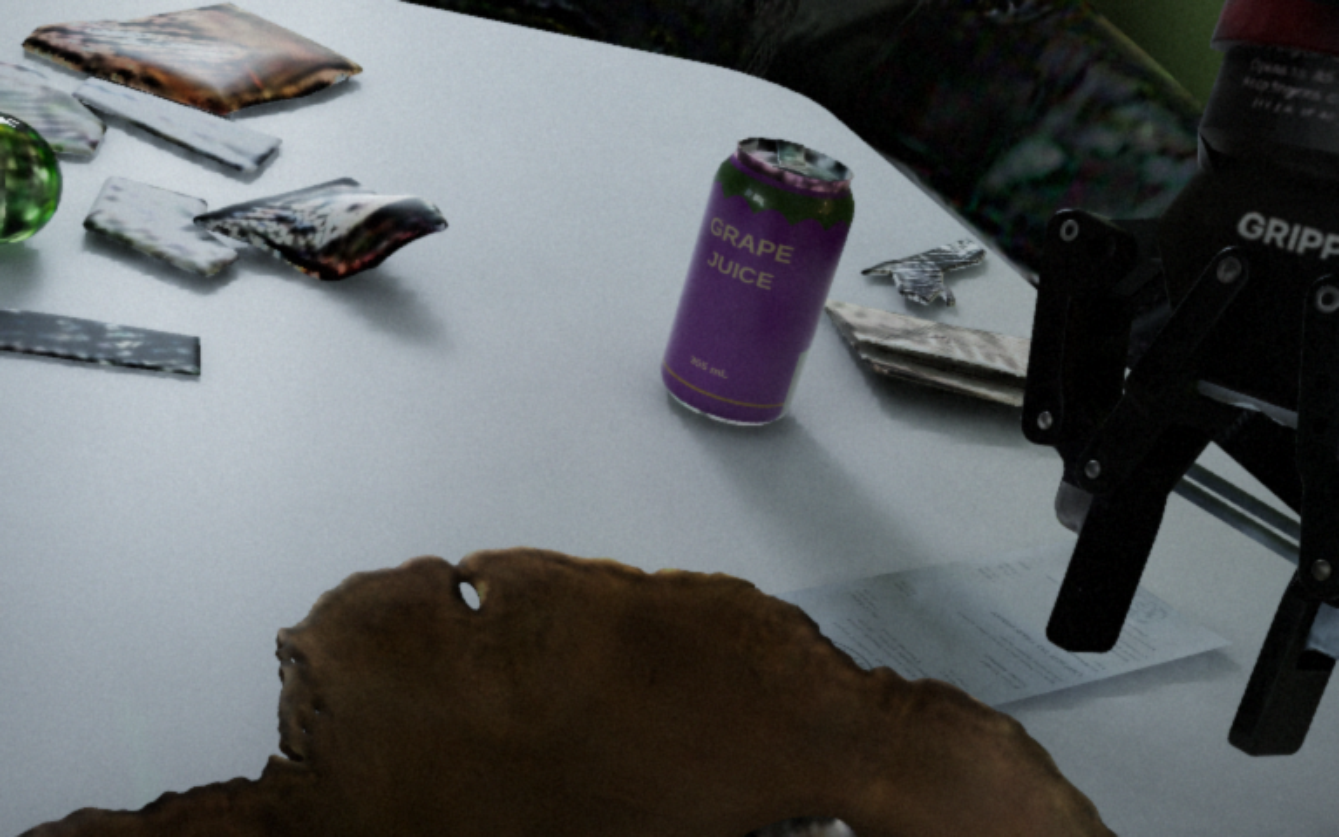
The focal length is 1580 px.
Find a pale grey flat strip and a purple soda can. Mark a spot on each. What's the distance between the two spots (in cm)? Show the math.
Pale grey flat strip: pixel (218, 136), depth ≈ 89.3 cm
Purple soda can: pixel (769, 326), depth ≈ 70.7 cm
Offset across the image ≈ 32.2 cm
Depth offset = 89.3 - 70.7 = 18.6 cm
Straight-line distance = √(offset across the image² + depth offset²) = √(32.2² + 18.6²) = 37.2 cm
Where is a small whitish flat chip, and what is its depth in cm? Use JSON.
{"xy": [157, 236], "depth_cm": 73.6}
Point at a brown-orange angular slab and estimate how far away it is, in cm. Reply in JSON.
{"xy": [194, 42], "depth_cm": 100.2}
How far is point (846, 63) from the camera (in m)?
2.236
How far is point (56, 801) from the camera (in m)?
0.409
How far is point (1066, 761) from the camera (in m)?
0.552
